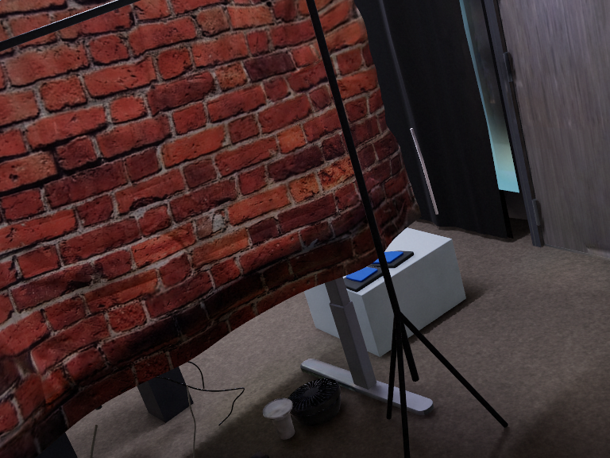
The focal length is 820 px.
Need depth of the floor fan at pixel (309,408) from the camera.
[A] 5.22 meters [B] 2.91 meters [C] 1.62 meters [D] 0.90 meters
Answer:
B
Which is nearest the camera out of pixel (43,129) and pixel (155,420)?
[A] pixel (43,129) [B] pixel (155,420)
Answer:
A
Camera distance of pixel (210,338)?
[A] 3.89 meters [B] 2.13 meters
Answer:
B
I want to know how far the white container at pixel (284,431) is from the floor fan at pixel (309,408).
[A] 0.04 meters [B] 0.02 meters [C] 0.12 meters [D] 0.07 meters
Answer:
C
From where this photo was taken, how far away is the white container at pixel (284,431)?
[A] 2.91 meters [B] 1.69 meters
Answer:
A
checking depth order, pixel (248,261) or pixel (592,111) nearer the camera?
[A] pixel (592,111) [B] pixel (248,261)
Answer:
B
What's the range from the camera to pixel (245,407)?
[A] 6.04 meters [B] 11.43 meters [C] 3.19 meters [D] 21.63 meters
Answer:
C
